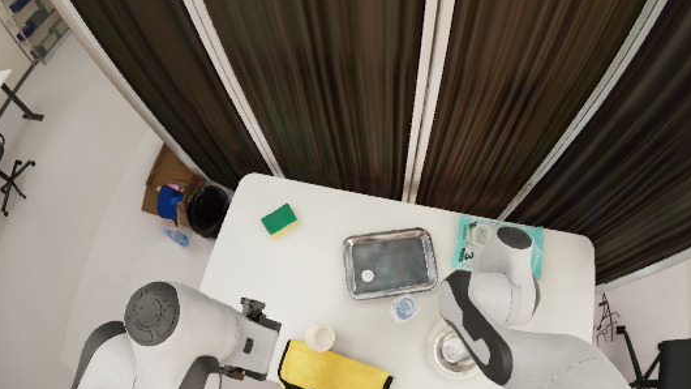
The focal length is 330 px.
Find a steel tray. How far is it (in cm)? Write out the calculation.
Pixel: (393, 253)
Edge pixels: (344, 270), (435, 257)
Size in the image = sqrt((435 - 344)^2 + (270 - 257)^2) = 92 px
True size: about 25.5 cm
Depth = focal length * true size / size in the image = 330 * 25.5 / 92 = 91.5 cm
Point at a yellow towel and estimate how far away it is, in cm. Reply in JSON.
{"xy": [351, 385], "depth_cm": 73.7}
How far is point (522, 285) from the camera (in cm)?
49.3
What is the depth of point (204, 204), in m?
1.614
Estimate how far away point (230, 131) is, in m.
1.030
